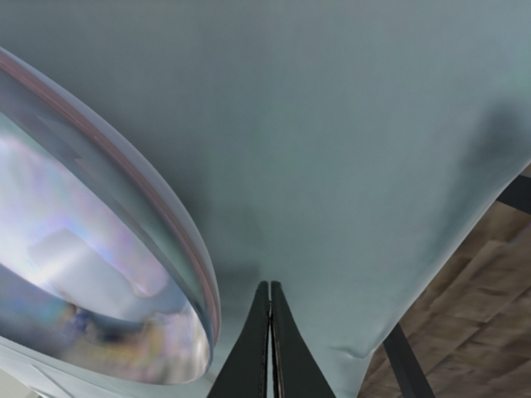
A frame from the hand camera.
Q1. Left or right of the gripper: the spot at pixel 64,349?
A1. For the spot at pixel 64,349, it's left.

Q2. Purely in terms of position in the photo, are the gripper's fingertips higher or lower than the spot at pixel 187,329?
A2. The gripper's fingertips are higher in the photo.

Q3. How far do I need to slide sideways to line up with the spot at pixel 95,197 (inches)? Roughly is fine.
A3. Probably 4 in to the left.

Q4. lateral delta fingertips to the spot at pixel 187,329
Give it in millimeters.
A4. Probably 59 mm to the left.

